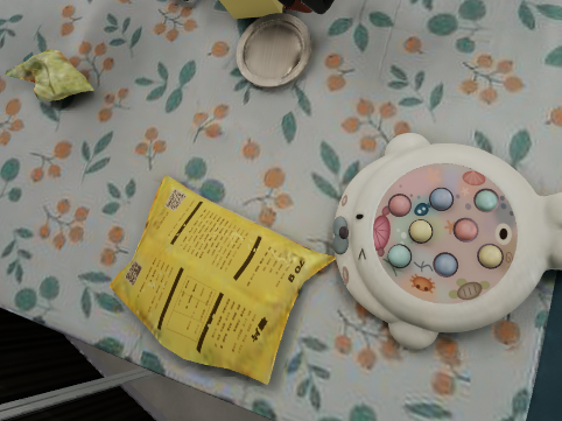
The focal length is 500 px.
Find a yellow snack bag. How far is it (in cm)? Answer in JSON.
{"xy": [238, 304], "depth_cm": 55.6}
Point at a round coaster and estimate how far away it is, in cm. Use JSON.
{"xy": [261, 54], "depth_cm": 65.7}
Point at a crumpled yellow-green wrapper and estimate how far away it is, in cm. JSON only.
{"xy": [40, 68], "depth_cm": 72.5}
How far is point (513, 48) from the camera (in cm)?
58.1
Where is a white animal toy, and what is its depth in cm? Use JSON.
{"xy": [429, 262], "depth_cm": 50.4}
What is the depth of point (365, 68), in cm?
62.1
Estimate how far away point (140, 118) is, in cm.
68.8
